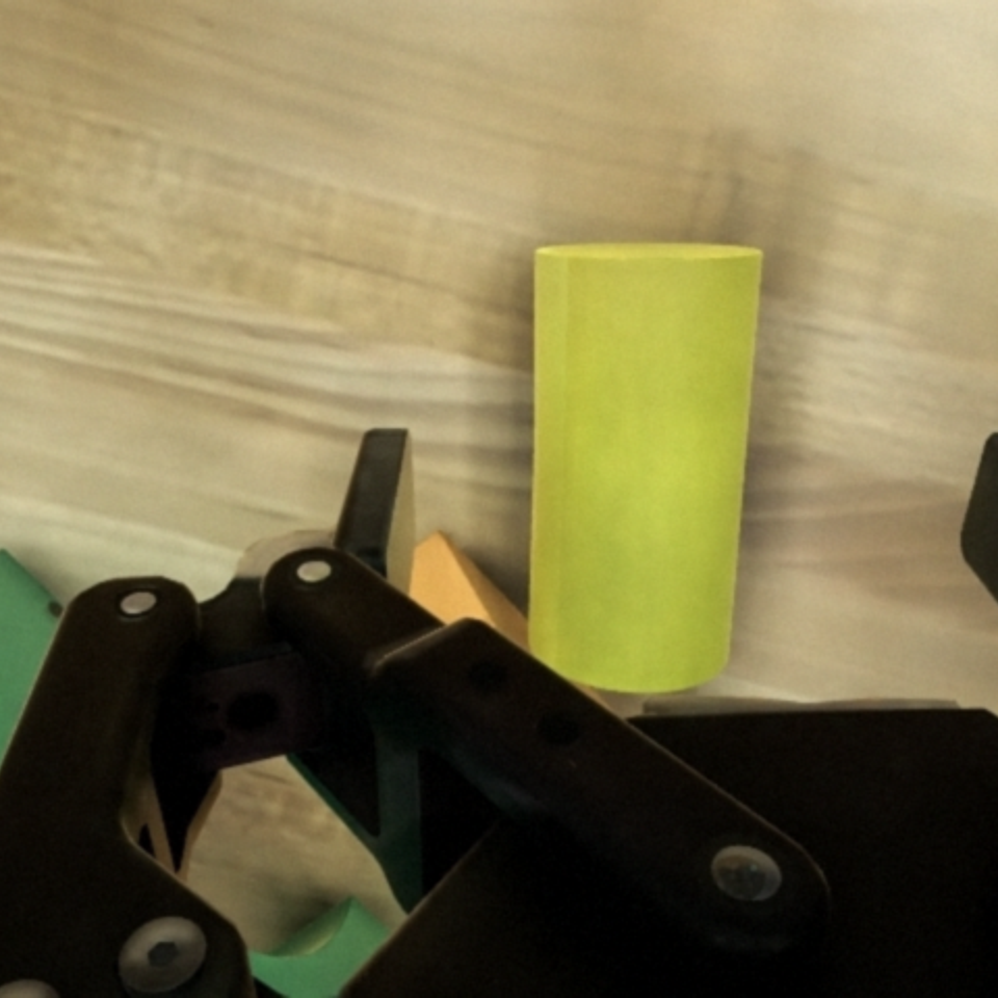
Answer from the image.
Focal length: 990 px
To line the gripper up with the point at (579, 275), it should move 1.7 centimeters left and 2.7 centimeters up.
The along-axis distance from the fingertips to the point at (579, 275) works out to 0.7 centimeters.
